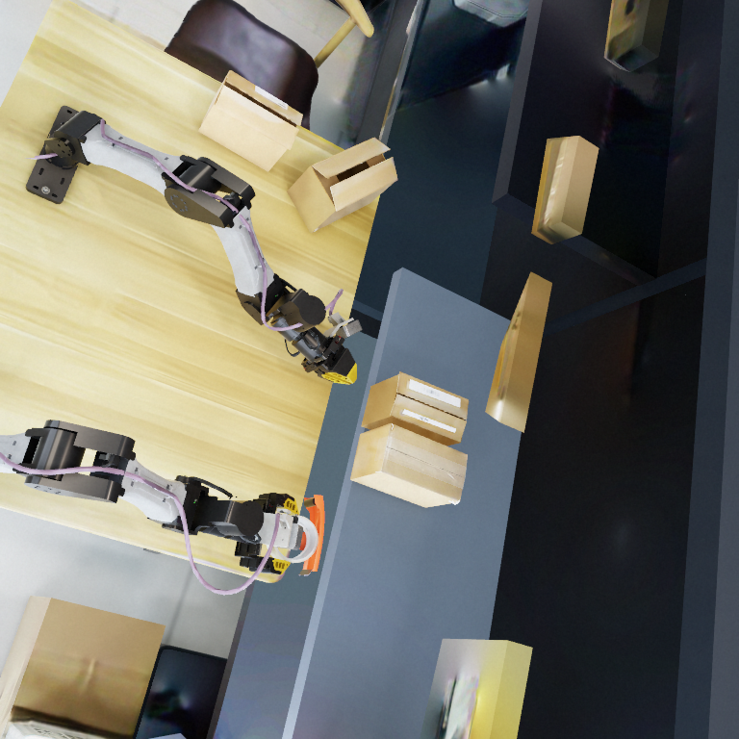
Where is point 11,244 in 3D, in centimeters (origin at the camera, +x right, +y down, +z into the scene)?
(-65.8, -22.9, 146.5)

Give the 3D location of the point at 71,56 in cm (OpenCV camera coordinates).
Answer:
(-59.9, -63.0, 160.7)

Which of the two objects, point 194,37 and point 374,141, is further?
point 194,37

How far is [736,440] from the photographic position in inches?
34.85

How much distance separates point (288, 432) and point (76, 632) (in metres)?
0.66

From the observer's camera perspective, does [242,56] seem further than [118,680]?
Yes

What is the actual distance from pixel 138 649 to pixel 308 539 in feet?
1.95

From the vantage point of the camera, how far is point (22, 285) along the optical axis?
1459 millimetres

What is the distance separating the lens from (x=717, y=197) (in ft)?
3.36

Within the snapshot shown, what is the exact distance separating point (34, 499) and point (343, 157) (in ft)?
3.01

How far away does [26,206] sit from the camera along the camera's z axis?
1495 millimetres

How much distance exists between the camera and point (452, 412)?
65.02 inches

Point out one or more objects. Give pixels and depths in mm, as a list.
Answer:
- open brown box (316, 203): 1723 mm

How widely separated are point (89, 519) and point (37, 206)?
593 millimetres

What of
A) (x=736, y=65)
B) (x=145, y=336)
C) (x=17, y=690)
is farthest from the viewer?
(x=17, y=690)

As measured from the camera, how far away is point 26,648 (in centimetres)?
177.7

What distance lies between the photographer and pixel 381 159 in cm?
177.5

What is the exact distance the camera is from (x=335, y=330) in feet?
5.18
